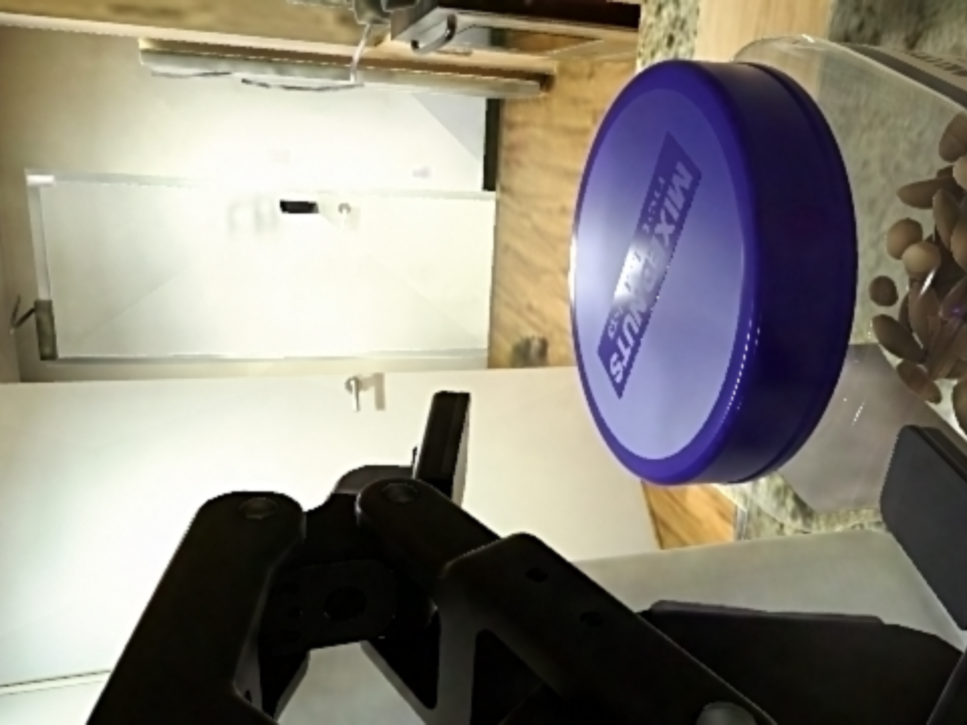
[request] Determine the axial distance between the fingertips and pixel <613, 198>.
[reply] 75 mm
[request] Project the fingertip-to-pixel <718, 375> vector onto the approach axis: how long is it?
[reply] 9 mm
[request] Which side of the fingers is pixel <613, 198> on, and how far over?
[reply] left 7 mm
[request] Is the gripper lined up with pixel <718, 375> to within 30 mm? True or false?
[reply] true
